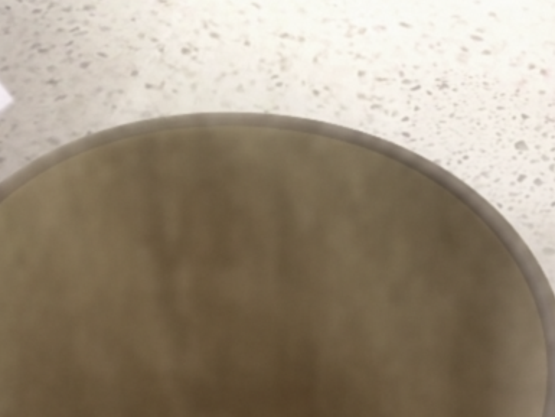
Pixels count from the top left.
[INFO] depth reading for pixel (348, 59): 36.3 centimetres
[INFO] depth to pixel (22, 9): 37.5 centimetres
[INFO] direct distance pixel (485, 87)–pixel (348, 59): 5.0 centimetres
